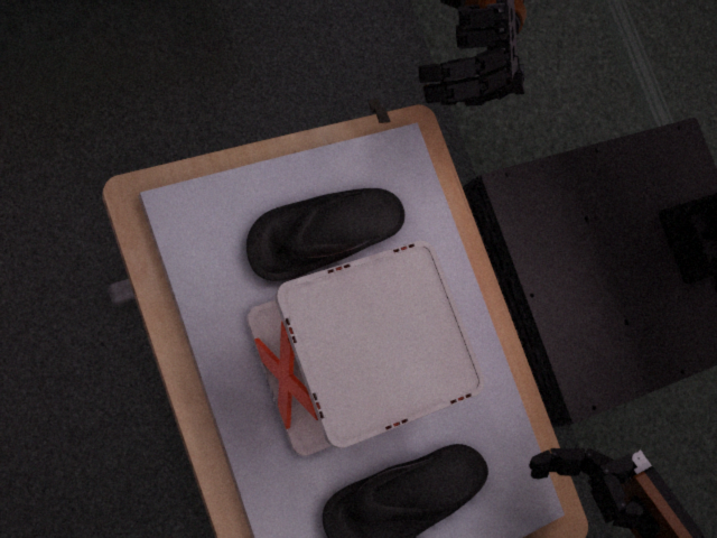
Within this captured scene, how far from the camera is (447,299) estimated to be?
146.1 centimetres

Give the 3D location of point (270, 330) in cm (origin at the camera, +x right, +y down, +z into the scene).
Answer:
(-13.5, 9.4, 152.3)

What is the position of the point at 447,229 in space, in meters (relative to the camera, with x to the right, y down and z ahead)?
(0.152, -0.068, 1.688)

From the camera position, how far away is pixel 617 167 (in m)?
2.149

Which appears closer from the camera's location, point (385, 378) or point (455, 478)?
point (385, 378)

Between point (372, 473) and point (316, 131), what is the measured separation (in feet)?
1.871

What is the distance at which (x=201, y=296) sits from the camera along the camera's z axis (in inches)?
59.29

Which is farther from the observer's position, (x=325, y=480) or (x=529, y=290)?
(x=529, y=290)

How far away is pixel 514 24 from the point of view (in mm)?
1600

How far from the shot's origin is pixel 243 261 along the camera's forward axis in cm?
154.3

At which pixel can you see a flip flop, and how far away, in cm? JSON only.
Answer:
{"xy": [378, 219], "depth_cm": 161.5}

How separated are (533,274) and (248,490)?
0.817 meters

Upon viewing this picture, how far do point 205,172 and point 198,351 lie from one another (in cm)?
29.3

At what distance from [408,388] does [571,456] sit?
28.4 centimetres

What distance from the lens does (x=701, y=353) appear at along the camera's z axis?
2112mm

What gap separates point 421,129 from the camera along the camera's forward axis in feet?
5.704

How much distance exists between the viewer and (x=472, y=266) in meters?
1.710

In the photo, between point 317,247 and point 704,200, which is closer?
point 317,247
